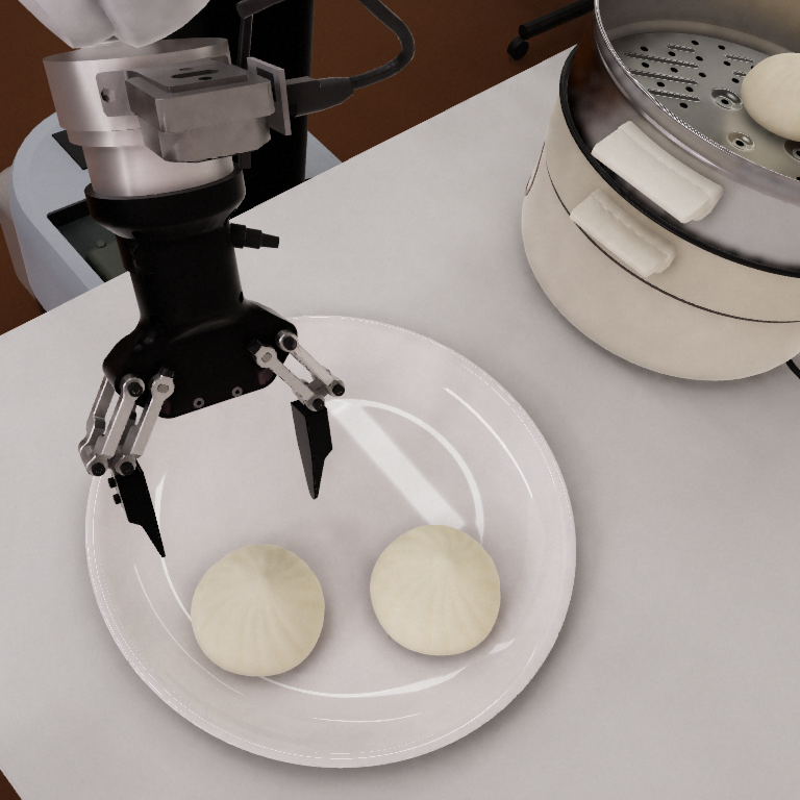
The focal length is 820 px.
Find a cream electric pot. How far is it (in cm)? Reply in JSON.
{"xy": [582, 298], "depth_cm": 65.4}
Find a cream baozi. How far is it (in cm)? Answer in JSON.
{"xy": [449, 613], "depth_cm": 48.6}
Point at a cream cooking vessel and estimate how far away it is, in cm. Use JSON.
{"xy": [738, 288], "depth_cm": 57.0}
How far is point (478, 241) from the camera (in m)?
0.732
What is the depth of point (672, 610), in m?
0.565
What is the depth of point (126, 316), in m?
0.619
